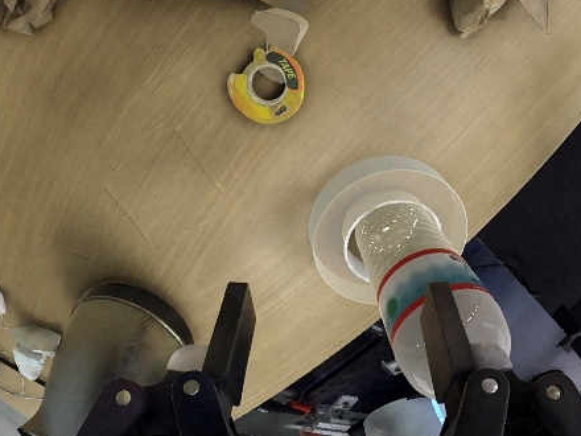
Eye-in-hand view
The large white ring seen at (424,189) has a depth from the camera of 9.5 inches.
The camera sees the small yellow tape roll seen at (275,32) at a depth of 8.1 inches.
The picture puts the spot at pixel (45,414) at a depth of 7.6 inches.
